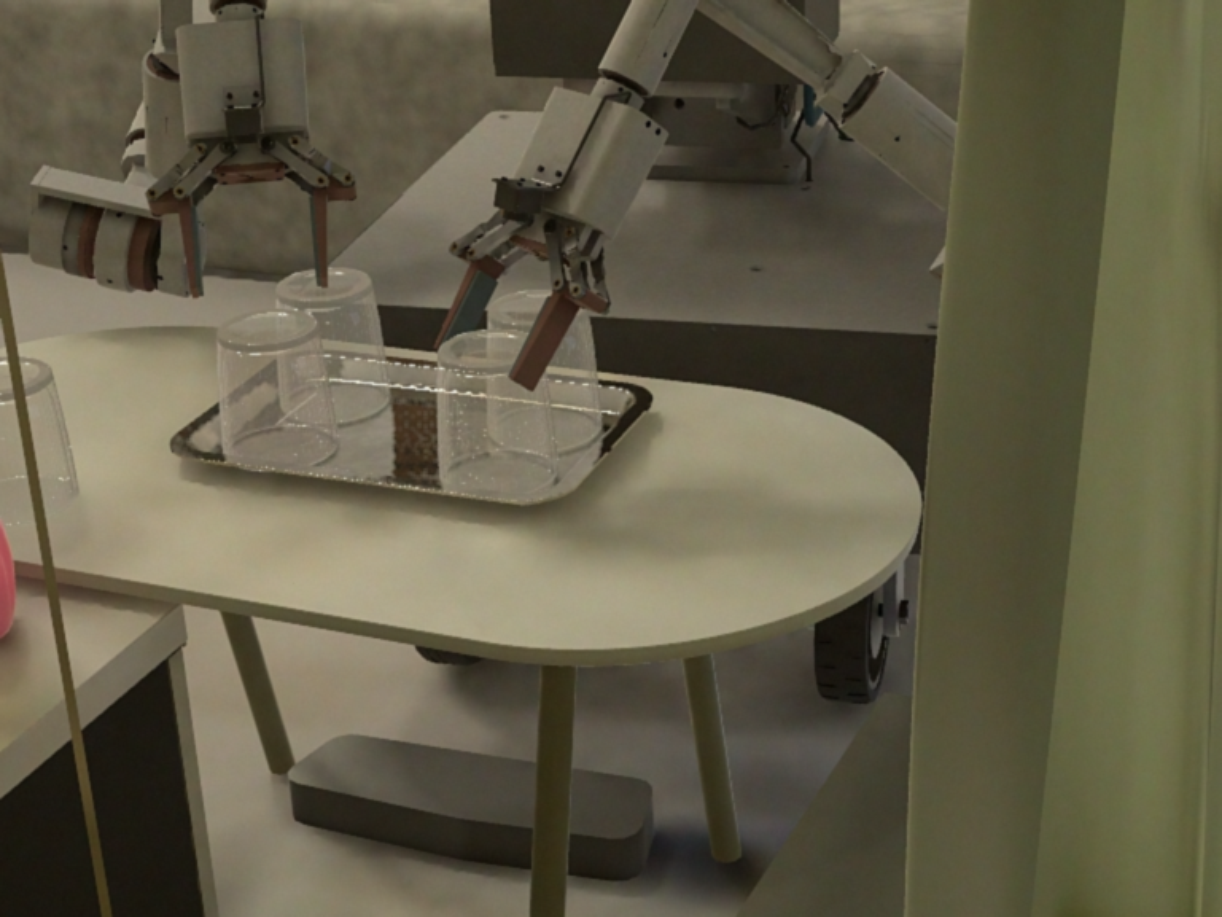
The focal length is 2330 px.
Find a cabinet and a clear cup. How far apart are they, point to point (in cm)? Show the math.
Cabinet: at (204, 852), depth ≈ 154.0 cm
Clear cup: at (263, 344), depth ≈ 156.8 cm
Gap in the image plane ≈ 33.9 cm
Depth gap = 156.8 - 154.0 = 2.8 cm
Straight-line distance = √(gap in the image plane² + depth gap²) = √(33.9² + 2.8²) = 34.0 cm
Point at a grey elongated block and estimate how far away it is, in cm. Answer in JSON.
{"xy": [373, 782], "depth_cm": 190.9}
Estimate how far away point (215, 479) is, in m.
1.60
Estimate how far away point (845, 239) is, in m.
2.03
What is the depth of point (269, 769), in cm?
200.7
